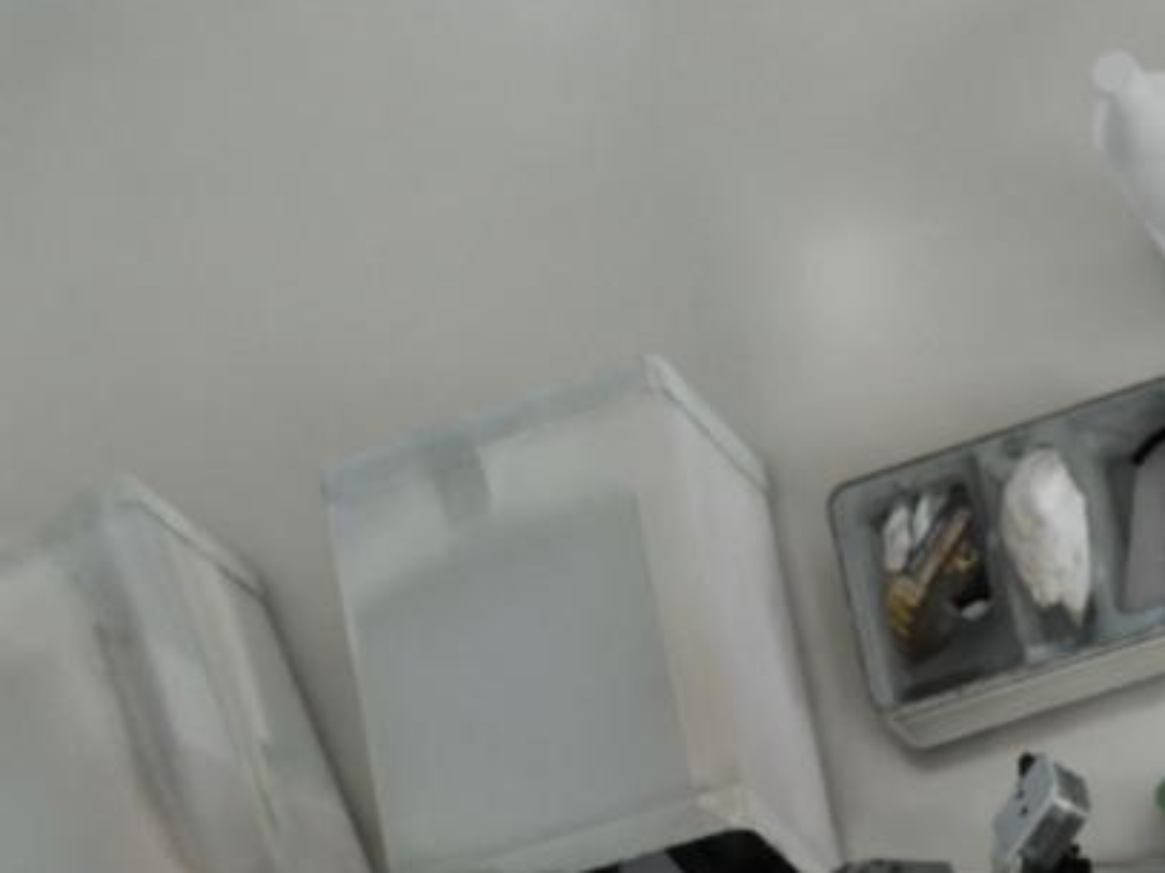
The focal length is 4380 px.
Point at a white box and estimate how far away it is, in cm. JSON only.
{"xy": [639, 665], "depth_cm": 236.5}
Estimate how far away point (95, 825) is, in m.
2.458
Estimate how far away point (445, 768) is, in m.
2.386
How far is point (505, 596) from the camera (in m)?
2.408
